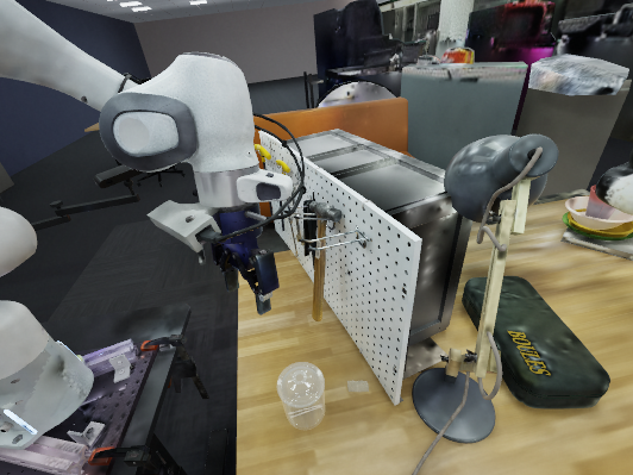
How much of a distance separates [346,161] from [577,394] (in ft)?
2.16

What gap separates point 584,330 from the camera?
0.77 metres

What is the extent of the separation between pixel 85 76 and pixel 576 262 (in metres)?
1.28

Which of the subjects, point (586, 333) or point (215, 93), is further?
point (586, 333)

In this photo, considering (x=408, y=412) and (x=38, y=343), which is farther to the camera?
(x=408, y=412)

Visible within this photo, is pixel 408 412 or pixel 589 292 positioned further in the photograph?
pixel 589 292

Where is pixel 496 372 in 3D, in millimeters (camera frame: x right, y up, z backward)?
(244, -183, -431)

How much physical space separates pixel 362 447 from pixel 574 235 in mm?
984

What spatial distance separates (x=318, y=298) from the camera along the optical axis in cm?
73.7

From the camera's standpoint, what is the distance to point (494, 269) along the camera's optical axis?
1.430ft

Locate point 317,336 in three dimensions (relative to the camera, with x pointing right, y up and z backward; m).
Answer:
(-0.003, -0.259, -0.803)

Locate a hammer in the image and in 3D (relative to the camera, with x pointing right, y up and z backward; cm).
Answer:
(317, 308), at (-0.2, -17.6, -75.2)

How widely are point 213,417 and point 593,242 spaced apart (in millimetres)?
1609

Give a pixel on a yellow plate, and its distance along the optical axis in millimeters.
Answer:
[632,227], 1010 millimeters

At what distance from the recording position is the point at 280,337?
0.81 meters

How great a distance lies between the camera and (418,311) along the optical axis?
71.3 centimetres

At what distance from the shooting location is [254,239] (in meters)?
0.43

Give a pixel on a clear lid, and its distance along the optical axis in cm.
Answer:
(300, 387), 56.6 cm

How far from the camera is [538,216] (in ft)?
3.99

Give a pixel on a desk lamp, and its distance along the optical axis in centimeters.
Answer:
(471, 176), 50.4 centimeters

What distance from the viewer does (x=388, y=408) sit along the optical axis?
63.7 centimetres

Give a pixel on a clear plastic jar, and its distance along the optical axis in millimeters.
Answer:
(298,417), 575 millimeters
